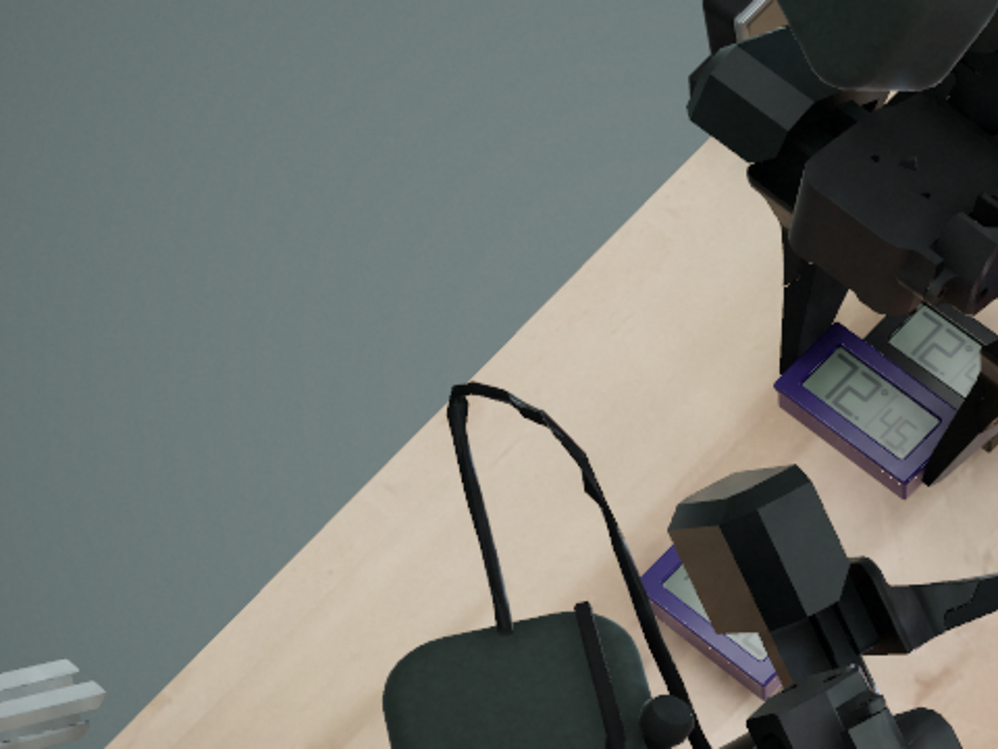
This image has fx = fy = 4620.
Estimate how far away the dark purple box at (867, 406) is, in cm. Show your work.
True span ≈ 3.5 cm
Endpoints: (835, 450), (898, 366)
Span in pixels = √((898 − 835)² + (450 − 366)²) = 105 px
Distance from the camera = focal length × true span ÷ span in pixels = 4620 × 3.5 ÷ 105 = 154.0 cm
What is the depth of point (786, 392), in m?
1.513
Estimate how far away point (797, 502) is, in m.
1.285
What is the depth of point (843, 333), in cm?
152.3
